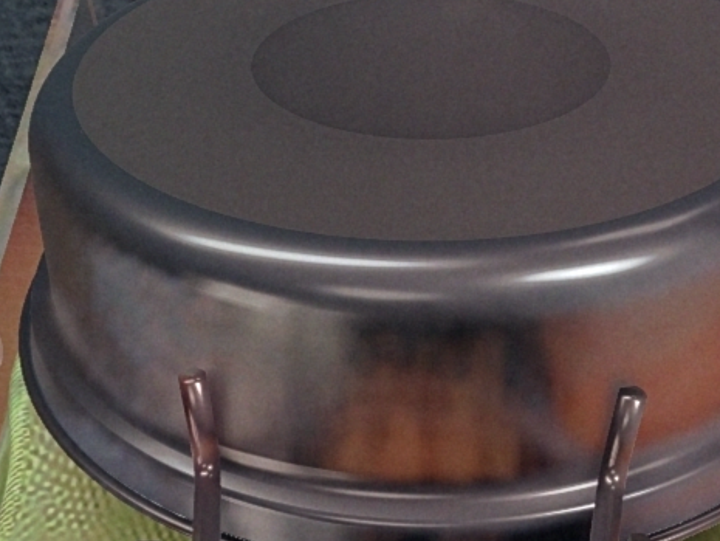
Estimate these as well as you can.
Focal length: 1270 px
Input: What distance separates the silver metal pot located at x=294, y=334 from the camera? No need to be exact. Spell it out.
Output: Eleven centimetres
Input: Would you say the spot at pixel x=572, y=420 sits under 7 centimetres away from the camera?
Output: No
Input: the depth at the spot at pixel x=110, y=475? No need to be exact. Spell it out.
Output: Thirteen centimetres
Input: What distance separates the spot at pixel x=130, y=129 from the camera? No need to be exact. Spell it out.
Output: Thirteen centimetres
